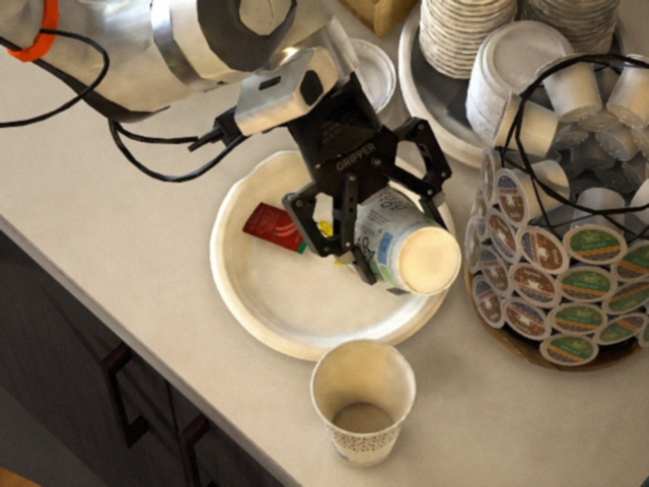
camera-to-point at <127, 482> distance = 7.6 feet.
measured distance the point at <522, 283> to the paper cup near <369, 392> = 0.6 feet.
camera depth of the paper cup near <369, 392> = 5.4 feet.
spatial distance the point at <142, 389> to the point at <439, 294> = 1.2 feet.
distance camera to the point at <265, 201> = 5.8 feet.
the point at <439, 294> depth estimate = 5.6 feet.
